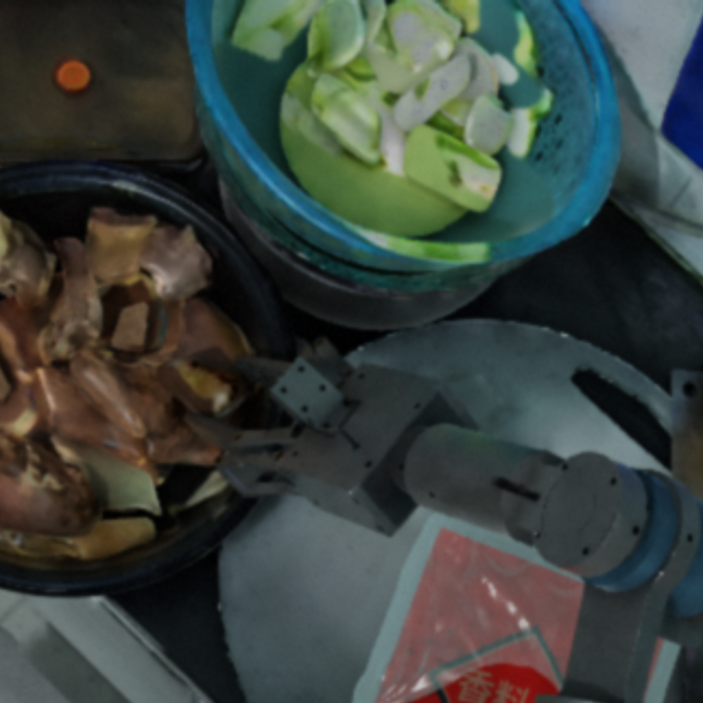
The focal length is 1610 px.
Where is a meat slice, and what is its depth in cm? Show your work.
Location: (184, 380)
Edge pixels: (157, 368), (239, 405)
Apparent size = sqrt((239 - 157)**2 + (405 - 368)**2) = 90 px
Real size ~ 6.0 cm
Depth = focal length * real size / apparent size = 1610 * 6.0 / 90 = 107.3 cm
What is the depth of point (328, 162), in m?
1.03
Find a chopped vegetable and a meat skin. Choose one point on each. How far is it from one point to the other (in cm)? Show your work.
Chopped vegetable: at (426, 88), depth ~ 105.2 cm
Meat skin: at (129, 230), depth ~ 107.8 cm
Difference across the image ~ 21.6 cm
Depth difference = 107.8 - 105.2 = 2.6 cm
Distance = sqrt(difference across the image**2 + depth difference**2) = sqrt(21.6**2 + 2.6**2) = 21.8 cm
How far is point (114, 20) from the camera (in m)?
1.12
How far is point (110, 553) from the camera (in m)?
1.04
